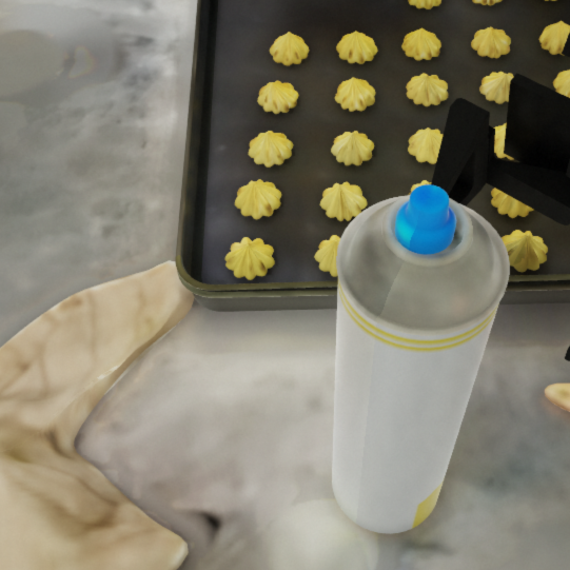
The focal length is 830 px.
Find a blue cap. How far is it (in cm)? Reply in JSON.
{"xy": [418, 231], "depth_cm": 29.8}
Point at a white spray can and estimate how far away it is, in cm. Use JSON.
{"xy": [440, 307], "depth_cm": 30.3}
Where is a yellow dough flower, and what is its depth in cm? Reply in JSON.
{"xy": [274, 102], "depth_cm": 67.5}
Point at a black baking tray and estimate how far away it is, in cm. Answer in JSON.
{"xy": [222, 298], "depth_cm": 56.4}
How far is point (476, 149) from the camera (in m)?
0.420
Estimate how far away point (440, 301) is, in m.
0.302
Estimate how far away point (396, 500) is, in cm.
44.4
